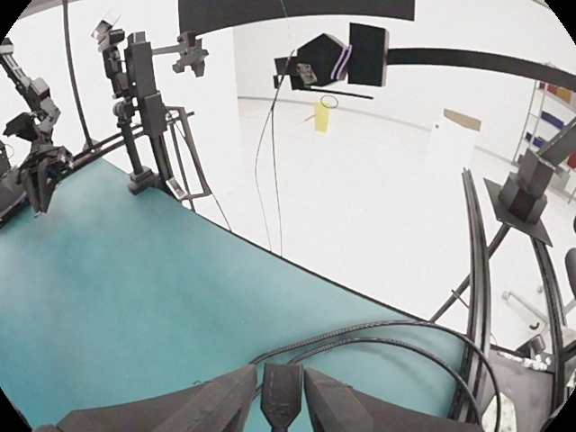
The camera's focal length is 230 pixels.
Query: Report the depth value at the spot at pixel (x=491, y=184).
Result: 334 millimetres
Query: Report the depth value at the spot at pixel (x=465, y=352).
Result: 137 millimetres
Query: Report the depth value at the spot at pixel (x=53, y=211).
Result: 314 millimetres
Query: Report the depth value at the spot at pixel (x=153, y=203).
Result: 317 millimetres
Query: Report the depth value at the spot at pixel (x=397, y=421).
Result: 32 millimetres
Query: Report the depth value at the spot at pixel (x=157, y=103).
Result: 253 millimetres
